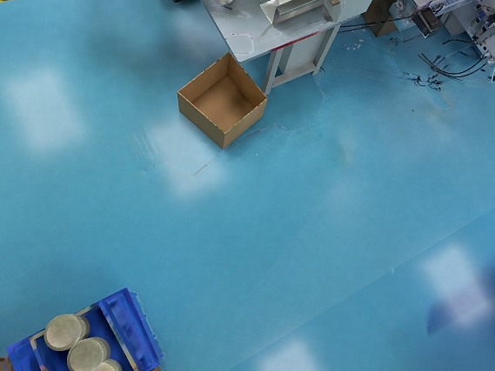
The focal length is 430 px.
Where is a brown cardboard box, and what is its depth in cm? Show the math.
Location: (225, 89)
Opposite edges: (194, 125), (251, 78)
Span in the image = sqrt((251 - 194)**2 + (125 - 78)**2) = 74 px
Real span ~ 41.1 cm
Distance from the camera = focal length * real span / span in the image = 430 * 41.1 / 74 = 238.8 cm
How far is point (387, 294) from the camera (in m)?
2.322
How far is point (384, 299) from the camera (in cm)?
231.2
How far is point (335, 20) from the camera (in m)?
2.112
